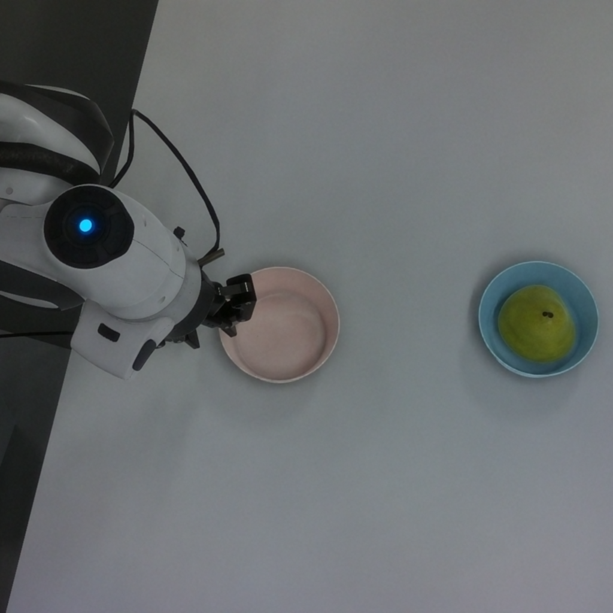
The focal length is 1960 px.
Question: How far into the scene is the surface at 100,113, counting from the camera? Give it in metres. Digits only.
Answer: 1.66

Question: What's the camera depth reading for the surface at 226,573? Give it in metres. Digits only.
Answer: 1.89

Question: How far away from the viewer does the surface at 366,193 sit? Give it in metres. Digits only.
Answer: 2.02

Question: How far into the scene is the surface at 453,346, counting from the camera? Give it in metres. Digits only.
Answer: 1.97

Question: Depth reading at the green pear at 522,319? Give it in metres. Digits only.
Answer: 1.90

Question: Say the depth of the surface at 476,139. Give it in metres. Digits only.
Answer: 2.04

